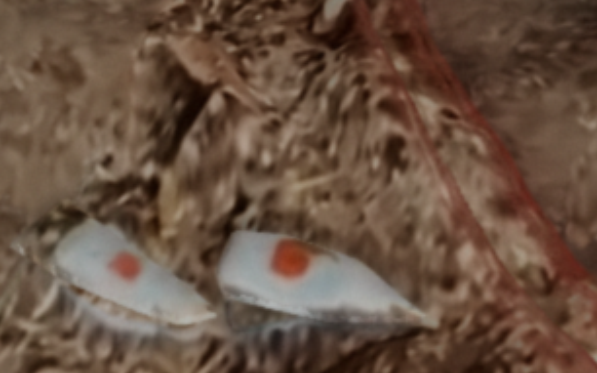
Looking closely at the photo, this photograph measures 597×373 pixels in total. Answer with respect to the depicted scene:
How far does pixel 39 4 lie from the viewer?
1.140ft

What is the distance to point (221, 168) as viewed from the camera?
31.8cm

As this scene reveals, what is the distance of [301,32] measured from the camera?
35.4cm

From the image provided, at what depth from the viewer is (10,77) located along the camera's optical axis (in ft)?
1.085

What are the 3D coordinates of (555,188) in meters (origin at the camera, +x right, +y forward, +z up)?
(0.106, 0.301, -0.001)

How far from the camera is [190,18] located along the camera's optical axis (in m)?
0.350

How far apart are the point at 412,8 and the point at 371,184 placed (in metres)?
0.094

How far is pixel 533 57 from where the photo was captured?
0.332 m

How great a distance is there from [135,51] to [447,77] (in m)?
0.144

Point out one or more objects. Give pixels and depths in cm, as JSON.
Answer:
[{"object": "white pointed scrap", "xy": [264, 270], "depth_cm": 28.0}]

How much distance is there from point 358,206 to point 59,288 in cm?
13.3

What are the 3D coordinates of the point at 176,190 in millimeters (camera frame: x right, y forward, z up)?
(-55, 321, -2)

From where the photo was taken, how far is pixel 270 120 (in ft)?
1.061

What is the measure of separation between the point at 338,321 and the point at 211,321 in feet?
0.180

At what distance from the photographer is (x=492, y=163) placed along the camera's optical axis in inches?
11.78
